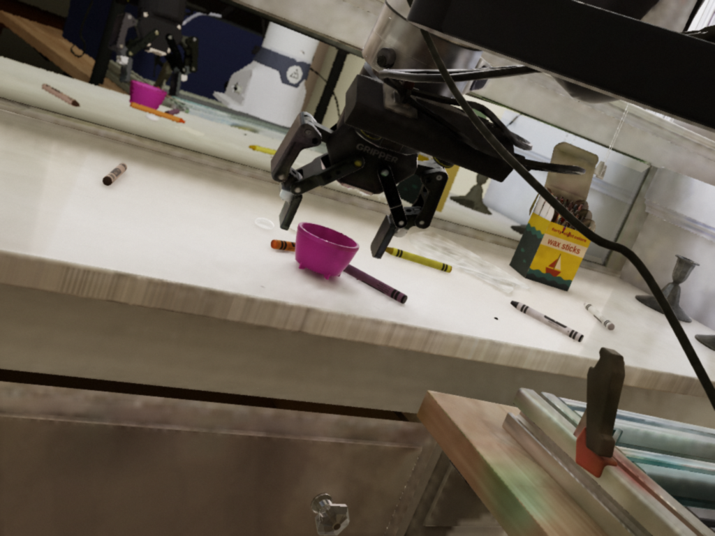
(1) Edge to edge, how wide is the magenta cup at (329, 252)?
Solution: 0.053 metres
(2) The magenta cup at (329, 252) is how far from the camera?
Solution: 0.704 metres
